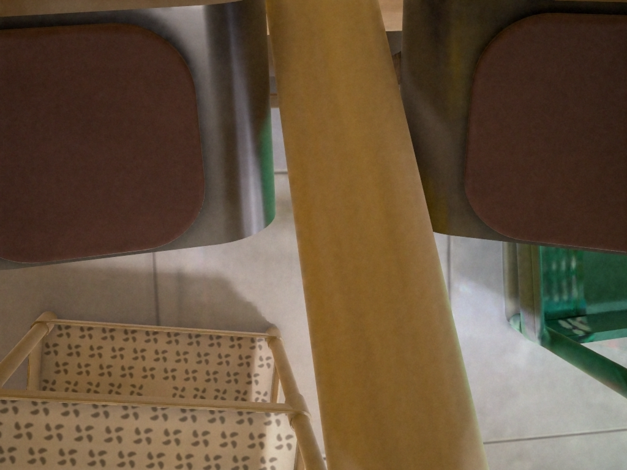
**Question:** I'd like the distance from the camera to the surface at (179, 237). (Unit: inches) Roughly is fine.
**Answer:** 4

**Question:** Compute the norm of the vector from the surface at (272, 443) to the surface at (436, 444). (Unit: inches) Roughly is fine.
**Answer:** 26

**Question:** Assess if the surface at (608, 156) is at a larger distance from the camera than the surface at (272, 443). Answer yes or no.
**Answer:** No.

